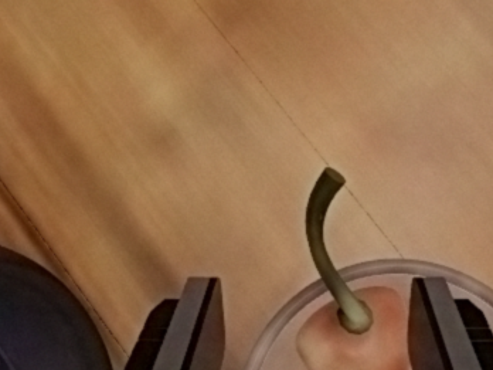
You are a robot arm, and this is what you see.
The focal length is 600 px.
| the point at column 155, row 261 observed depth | 32.7 centimetres |
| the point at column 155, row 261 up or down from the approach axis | Down |
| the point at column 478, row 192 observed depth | 33.2 centimetres |
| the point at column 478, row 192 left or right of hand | Right |
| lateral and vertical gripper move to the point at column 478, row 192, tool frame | Right by 9.0 centimetres, down by 5.1 centimetres |
